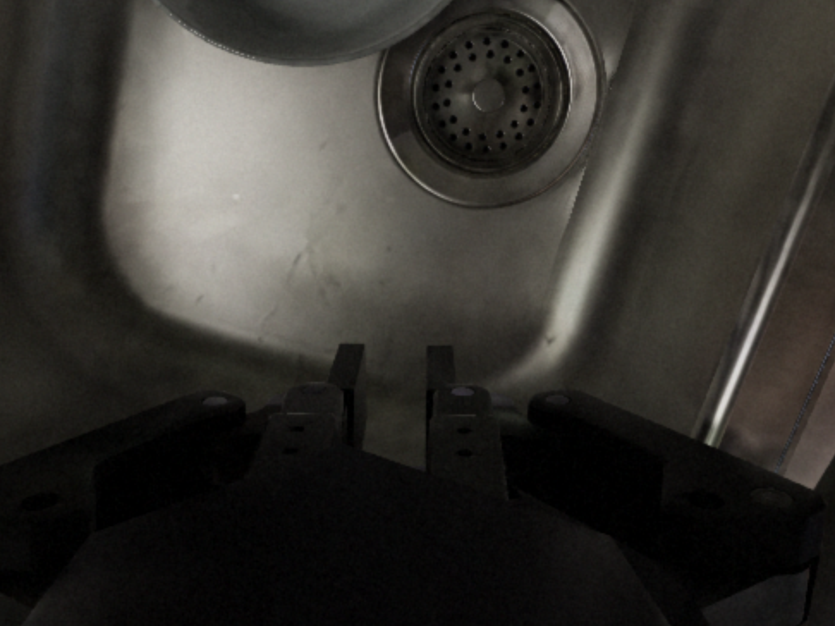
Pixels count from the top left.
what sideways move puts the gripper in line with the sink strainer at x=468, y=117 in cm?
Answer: 3.2 to the right
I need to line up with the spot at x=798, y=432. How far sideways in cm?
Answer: 15.0 to the right
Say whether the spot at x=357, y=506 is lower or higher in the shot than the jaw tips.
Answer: Lower.
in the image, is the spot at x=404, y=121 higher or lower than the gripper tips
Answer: Higher.
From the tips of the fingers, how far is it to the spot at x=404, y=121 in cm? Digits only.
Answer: 24.6
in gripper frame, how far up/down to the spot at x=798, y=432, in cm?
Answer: 4.9 down
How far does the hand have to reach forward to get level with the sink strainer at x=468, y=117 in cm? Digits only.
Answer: 26.1
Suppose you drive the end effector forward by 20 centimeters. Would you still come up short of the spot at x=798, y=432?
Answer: No.
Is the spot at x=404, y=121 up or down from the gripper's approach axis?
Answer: up
